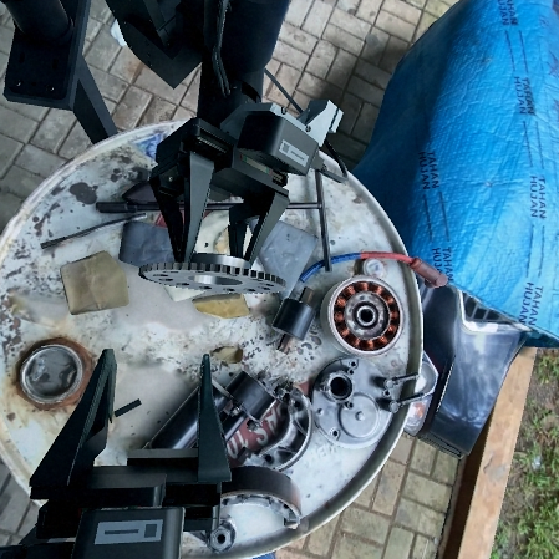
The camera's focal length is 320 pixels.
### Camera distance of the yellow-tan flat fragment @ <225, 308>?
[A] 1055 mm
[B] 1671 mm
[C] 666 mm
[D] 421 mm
[D]

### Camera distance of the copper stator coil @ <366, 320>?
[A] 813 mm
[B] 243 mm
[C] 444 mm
[C]

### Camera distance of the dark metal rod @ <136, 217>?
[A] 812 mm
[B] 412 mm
[B]

